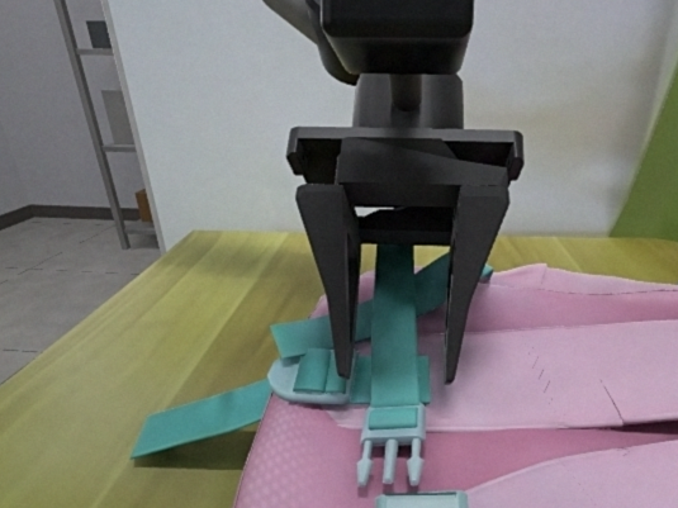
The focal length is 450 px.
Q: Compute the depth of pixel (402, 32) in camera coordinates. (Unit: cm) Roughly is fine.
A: approx. 12 cm
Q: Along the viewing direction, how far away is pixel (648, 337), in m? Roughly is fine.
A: approx. 0.21 m
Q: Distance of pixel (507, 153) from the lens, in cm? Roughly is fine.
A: approx. 19 cm
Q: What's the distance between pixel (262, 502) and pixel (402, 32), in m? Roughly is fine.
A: approx. 0.16 m
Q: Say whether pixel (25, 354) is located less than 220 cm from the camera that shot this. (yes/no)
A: yes
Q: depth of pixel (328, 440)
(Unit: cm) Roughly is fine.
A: approx. 19 cm
